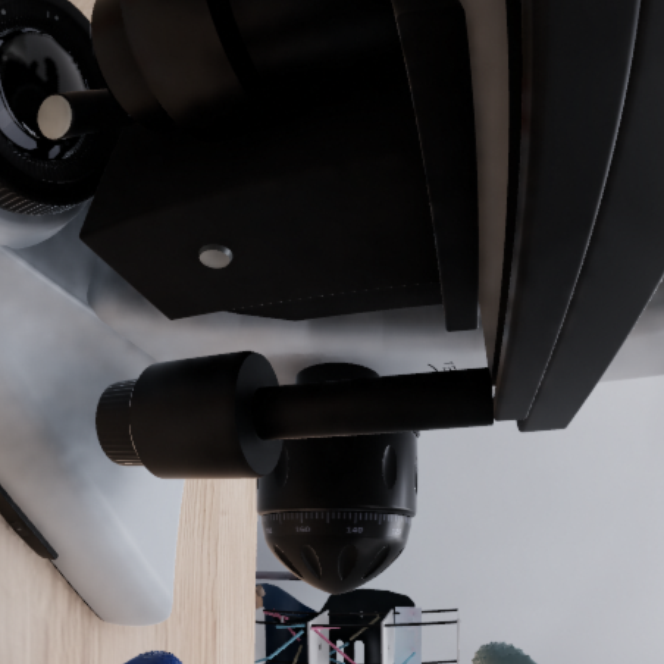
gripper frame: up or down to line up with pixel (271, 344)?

up

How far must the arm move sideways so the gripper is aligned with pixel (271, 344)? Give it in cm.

left by 1.8 cm

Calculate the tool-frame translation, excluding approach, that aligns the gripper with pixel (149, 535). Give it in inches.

left by 3.0 in; down by 1.1 in

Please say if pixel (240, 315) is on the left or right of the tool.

left

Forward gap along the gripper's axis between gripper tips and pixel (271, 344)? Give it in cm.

6.9 cm

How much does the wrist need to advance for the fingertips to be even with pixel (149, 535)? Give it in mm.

73 mm

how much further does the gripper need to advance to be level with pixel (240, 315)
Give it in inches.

2.6 in

